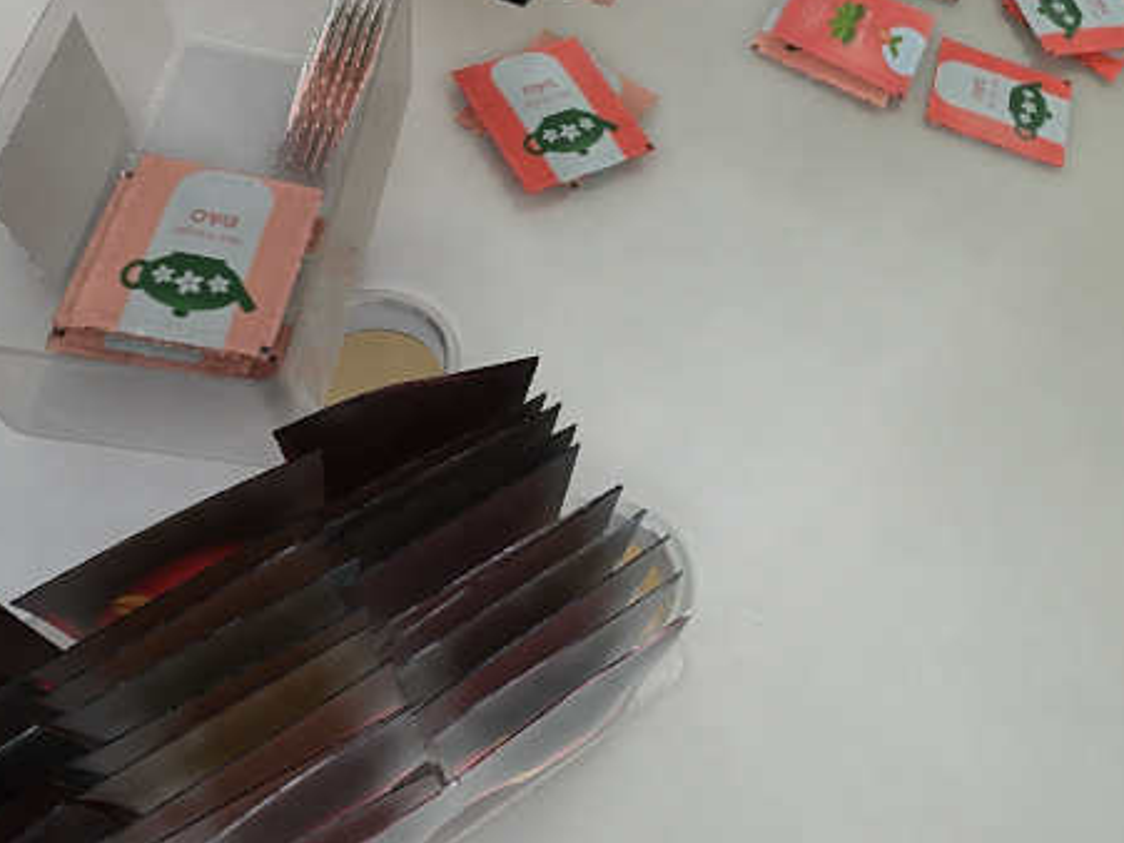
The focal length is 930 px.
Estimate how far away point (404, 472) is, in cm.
24.9
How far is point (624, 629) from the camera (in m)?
0.253
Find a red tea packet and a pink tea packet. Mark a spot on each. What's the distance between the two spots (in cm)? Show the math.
Red tea packet: at (562, 110), depth ≈ 42.0 cm
Pink tea packet: at (168, 225), depth ≈ 32.7 cm
Offset across the image ≈ 15.0 cm
Depth offset = 42.0 − 32.7 = 9.3 cm
Distance = √(offset across the image² + depth offset²) = √(15.0² + 9.3²) = 17.6 cm
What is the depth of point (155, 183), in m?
0.335
